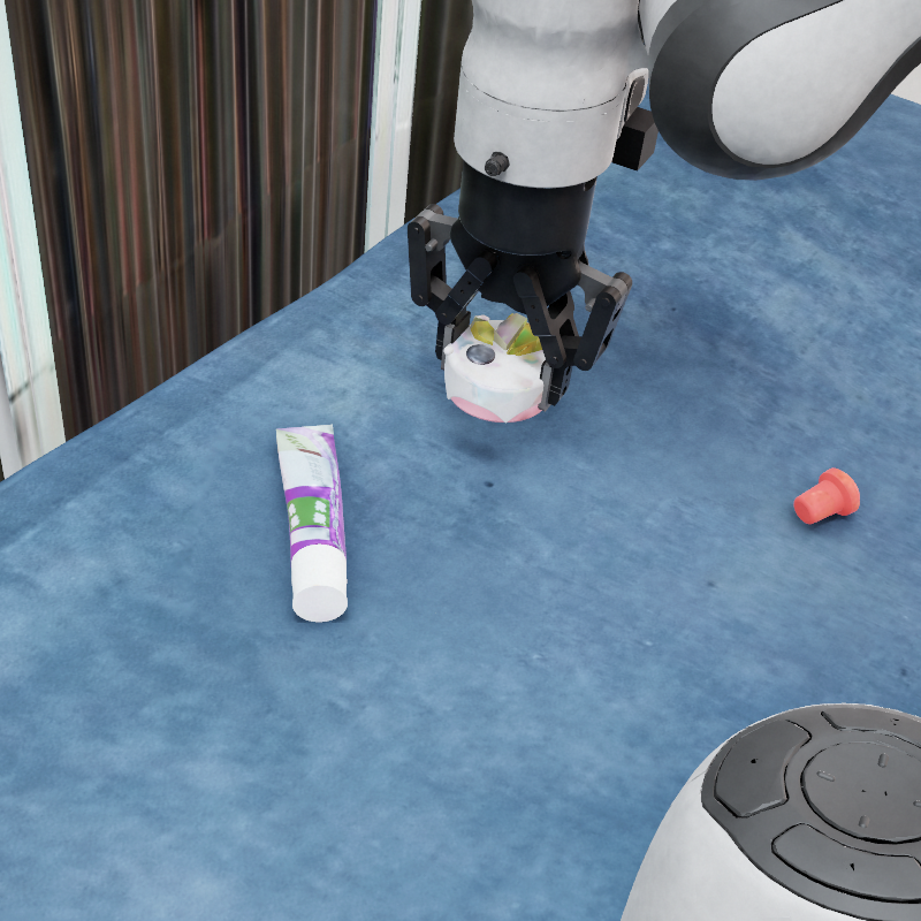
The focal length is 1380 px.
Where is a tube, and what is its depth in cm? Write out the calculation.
Position in the image: (311, 520)
Opposite edges: (285, 497), (340, 491)
Span in pixels = sqrt((340 - 285)^2 + (497 - 491)^2) = 55 px
True span: about 3.5 cm
Distance = focal length * true span / span in pixels = 1380 * 3.5 / 55 = 87.8 cm
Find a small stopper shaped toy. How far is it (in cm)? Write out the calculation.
Position in the image: (817, 501)
Opposite edges: (806, 523), (852, 479)
Span in pixels = sqrt((852 - 806)^2 + (523 - 479)^2) = 64 px
True span: about 4.0 cm
Distance = focal length * true span / span in pixels = 1380 * 4.0 / 64 = 86.2 cm
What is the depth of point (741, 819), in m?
0.313
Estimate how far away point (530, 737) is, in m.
0.749
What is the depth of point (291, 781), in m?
0.721
